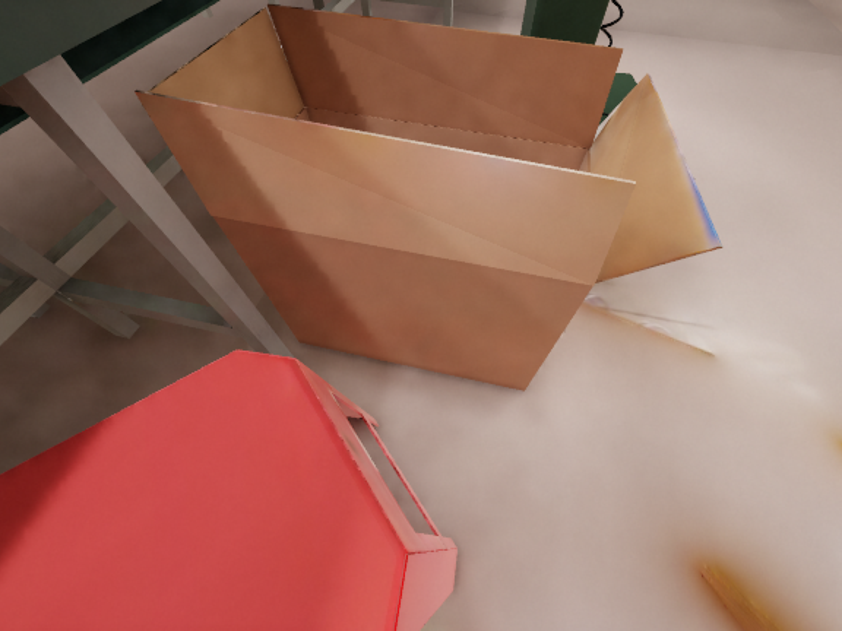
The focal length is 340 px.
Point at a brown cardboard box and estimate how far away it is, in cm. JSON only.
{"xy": [389, 149], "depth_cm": 37.7}
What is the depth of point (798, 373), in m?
0.89
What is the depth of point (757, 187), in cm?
130.3
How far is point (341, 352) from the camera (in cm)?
89.1
